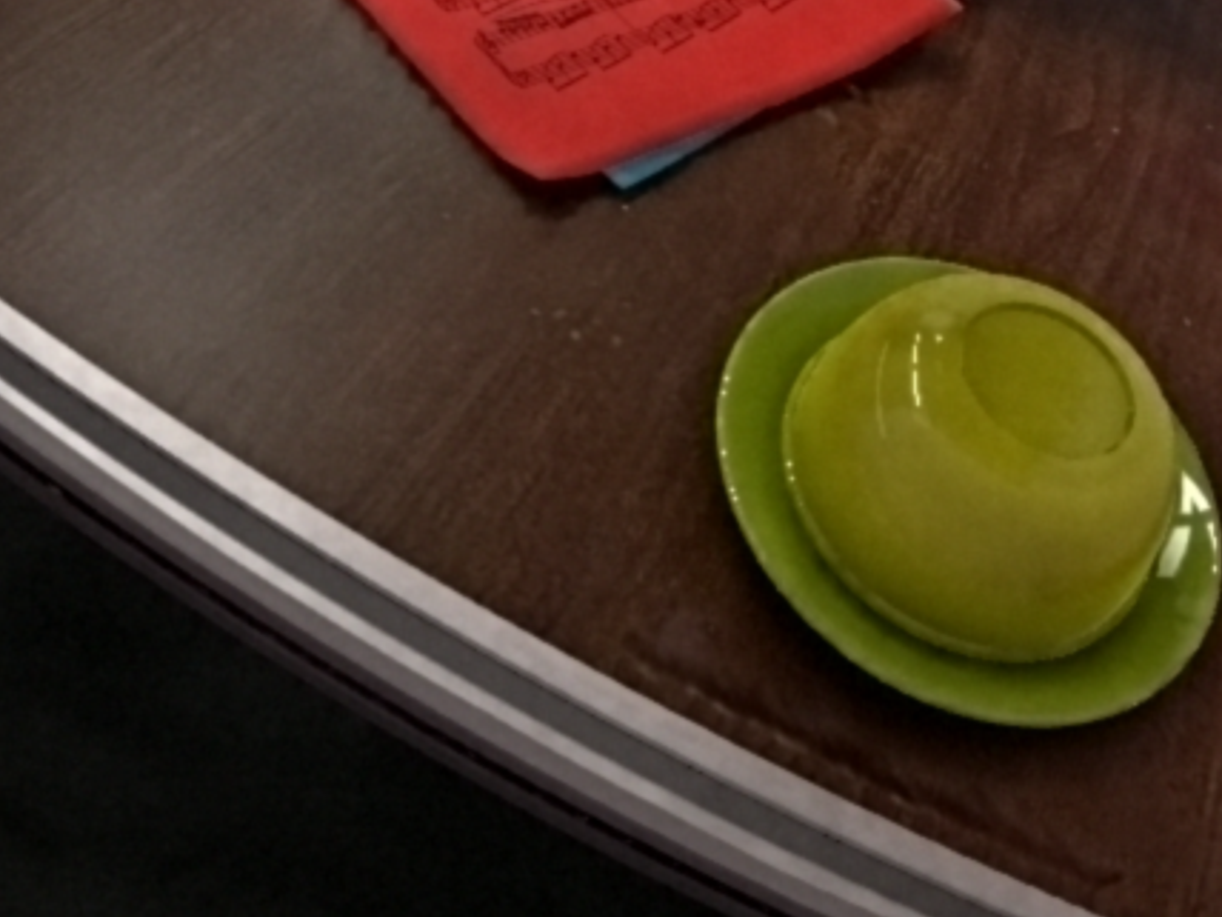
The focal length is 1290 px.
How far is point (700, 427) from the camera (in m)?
0.355
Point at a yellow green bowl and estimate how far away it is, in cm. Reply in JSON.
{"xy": [1052, 492], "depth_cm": 30.4}
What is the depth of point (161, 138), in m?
0.364
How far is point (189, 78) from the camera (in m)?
0.385
